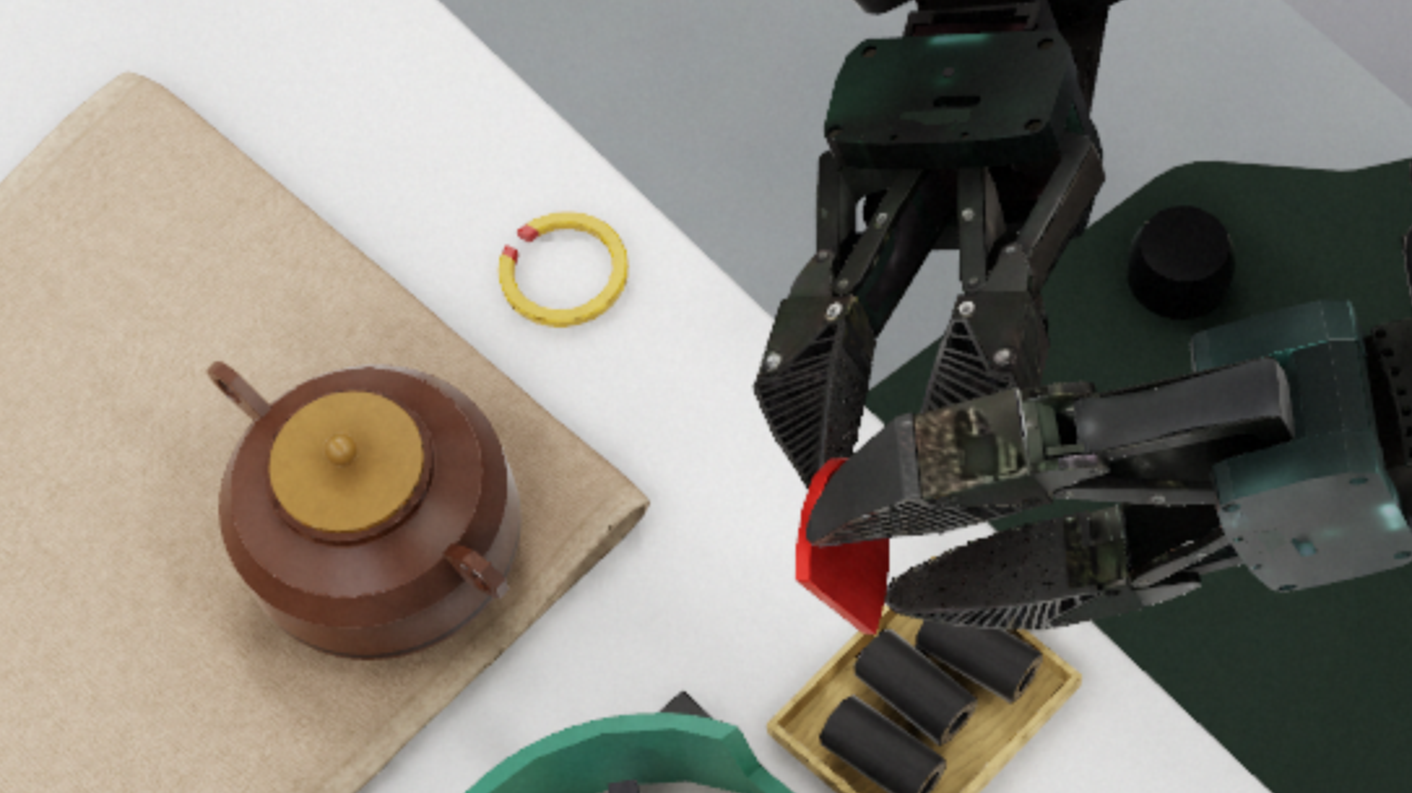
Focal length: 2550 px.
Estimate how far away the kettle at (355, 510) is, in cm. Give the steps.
True span ≈ 11.8 cm
Edges: (219, 510), (520, 510)
Apparent span = 520 - 219 = 301 px
Depth = focal length * true span / apparent span = 2550 * 11.8 / 301 = 100.0 cm
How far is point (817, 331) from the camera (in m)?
0.81
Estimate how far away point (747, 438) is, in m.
1.08
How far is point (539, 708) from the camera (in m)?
1.03
